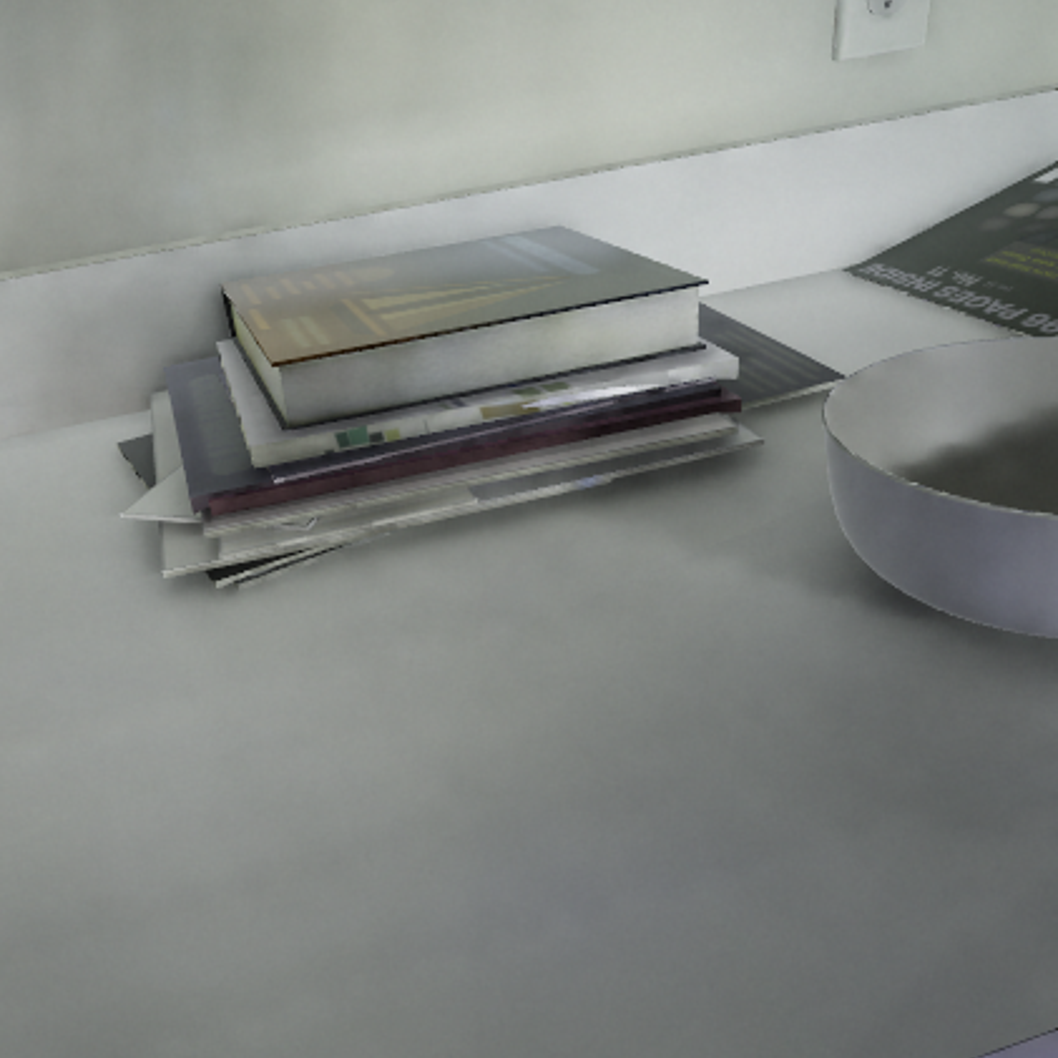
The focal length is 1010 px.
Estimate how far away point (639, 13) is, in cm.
67.3
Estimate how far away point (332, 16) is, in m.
0.626
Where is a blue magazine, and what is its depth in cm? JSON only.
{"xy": [209, 451], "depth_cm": 53.1}
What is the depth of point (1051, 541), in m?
0.322
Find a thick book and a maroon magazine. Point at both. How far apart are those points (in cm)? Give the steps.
Thick book: at (561, 280), depth ~ 56.8 cm
Maroon magazine: at (252, 496), depth ~ 48.6 cm
Difference across the image ~ 20.6 cm
Depth difference = 56.8 - 48.6 = 8.2 cm
Total distance = sqrt(difference across the image**2 + depth difference**2) = sqrt(20.6**2 + 8.2**2) = 22.2 cm
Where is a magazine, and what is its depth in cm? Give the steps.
Pixel: (378, 491)
Edges: (203, 523), (738, 424)
Span in pixels = sqrt((738 - 203)**2 + (523 - 424)**2) = 544 px
Physical span ~ 27.1 cm
Distance = focal length * physical span / span in pixels = 1010 * 27.1 / 544 = 50.3 cm
